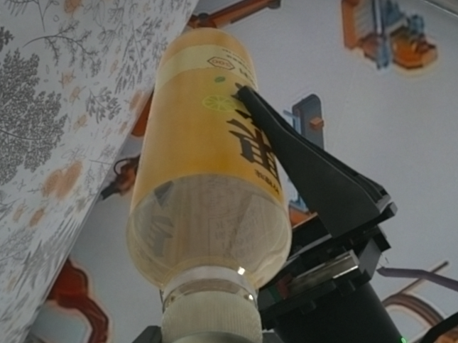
1. Is the yellow bottle seen at (194, 245) inside 0.06 m of the manipulator's finger tips? Write 1 for yes and 0 for no.
1
